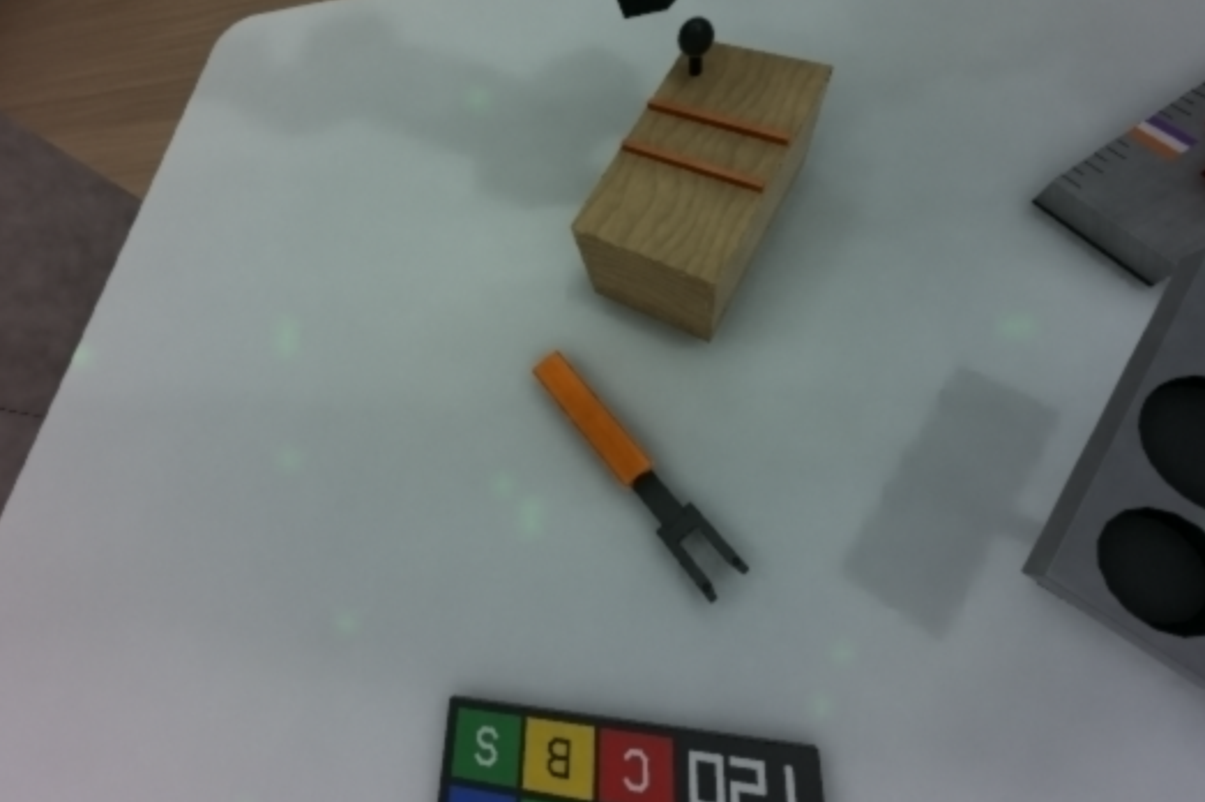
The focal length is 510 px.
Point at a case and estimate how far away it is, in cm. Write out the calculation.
Pixel: (680, 199)
Endpoints: (629, 306), (763, 50)
Span in the image = √((763 − 629)² + (306 − 50)²) = 289 px
True span ≈ 11.0 cm
Distance = focal length × true span ÷ span in the image = 510 × 11.0 ÷ 289 = 19.4 cm
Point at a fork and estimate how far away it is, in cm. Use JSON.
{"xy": [623, 459], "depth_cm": 18.9}
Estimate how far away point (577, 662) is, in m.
0.180
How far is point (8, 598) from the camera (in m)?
0.242
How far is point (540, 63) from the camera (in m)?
0.300
